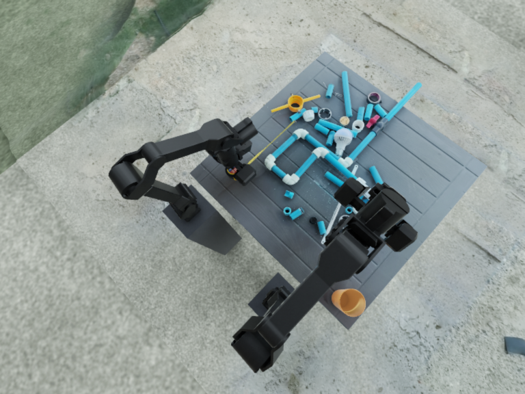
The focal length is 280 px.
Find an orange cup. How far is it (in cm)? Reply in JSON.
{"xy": [349, 301], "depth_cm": 85.9}
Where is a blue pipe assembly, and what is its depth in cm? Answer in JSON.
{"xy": [322, 150], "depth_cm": 96.9}
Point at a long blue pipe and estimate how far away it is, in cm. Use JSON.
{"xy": [346, 92], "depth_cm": 106.4}
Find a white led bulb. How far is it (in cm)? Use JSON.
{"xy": [340, 137], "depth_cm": 97.5}
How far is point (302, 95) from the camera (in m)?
1.099
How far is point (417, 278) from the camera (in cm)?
158.9
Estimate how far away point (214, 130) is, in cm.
69.9
